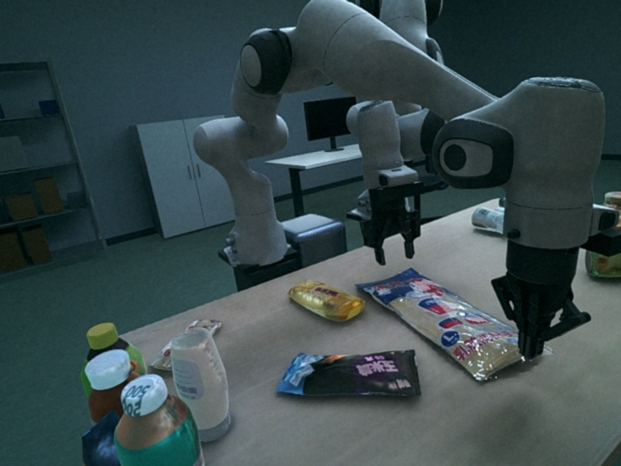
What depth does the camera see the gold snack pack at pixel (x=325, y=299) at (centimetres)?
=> 75.4
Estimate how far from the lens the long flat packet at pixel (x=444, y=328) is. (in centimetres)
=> 62.3
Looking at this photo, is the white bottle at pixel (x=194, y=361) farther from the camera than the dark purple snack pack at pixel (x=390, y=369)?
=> no
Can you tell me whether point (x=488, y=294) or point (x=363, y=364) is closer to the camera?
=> point (x=363, y=364)
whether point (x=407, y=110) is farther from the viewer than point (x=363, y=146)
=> yes
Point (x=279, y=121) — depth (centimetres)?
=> 97.4
